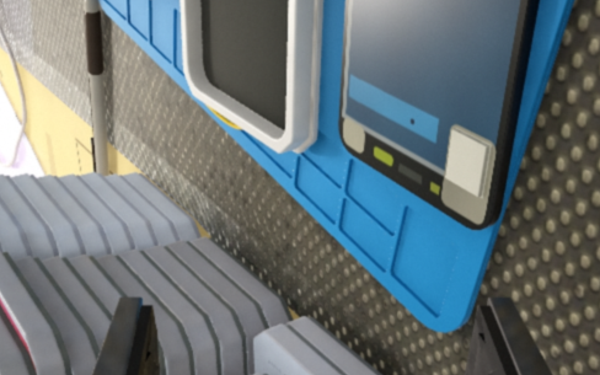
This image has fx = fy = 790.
The estimated distance from the surface at (489, 320) to the surface at (230, 182) is 254 mm.
Weighing the surface at (489, 320) against the surface at (92, 358) for camera distance, the nearer is the surface at (489, 320).
The range from the camera to the surface at (534, 374) is 125 mm.
Relative to the camera, the surface at (342, 124) sits at a depth of 276 mm.
In camera coordinates, the surface at (230, 182) has a depth of 382 mm.
The surface at (523, 178) sits 224 mm from the camera.
The surface at (110, 35) lies at roughly 467 mm from the camera.
The segment joining the surface at (523, 178) and the surface at (342, 124) has a length of 73 mm.
